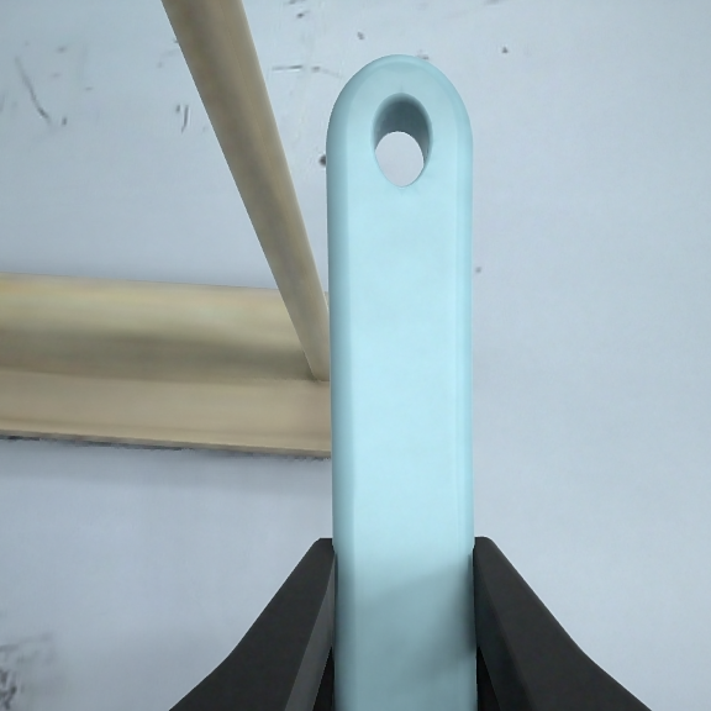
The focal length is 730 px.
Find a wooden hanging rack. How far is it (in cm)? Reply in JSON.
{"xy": [253, 367], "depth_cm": 34.1}
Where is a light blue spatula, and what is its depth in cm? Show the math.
Position in the image: (404, 506)
Edge pixels: (329, 383), (472, 382)
Size in pixels = sqrt((472 - 329)**2 + (383 - 382)**2) = 143 px
Physical size ~ 2.0 cm
Distance = focal length * physical size / size in pixels = 730 * 2.0 / 143 = 10.2 cm
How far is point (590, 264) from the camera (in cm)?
38.0
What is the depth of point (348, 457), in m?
0.10
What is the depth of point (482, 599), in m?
0.09
